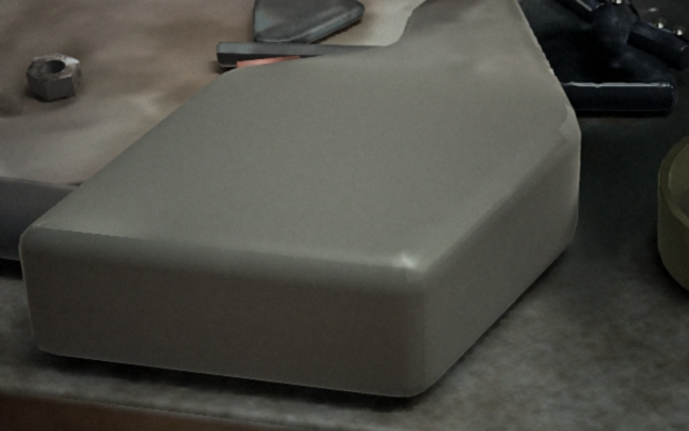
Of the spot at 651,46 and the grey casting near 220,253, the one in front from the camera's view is the grey casting near 220,253.
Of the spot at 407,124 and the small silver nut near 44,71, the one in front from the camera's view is the spot at 407,124.
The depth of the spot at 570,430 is 0.553 m.
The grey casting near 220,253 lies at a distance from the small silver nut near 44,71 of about 0.156 m.
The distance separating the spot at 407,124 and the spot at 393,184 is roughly 0.026 m.
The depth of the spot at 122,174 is 0.568 m.
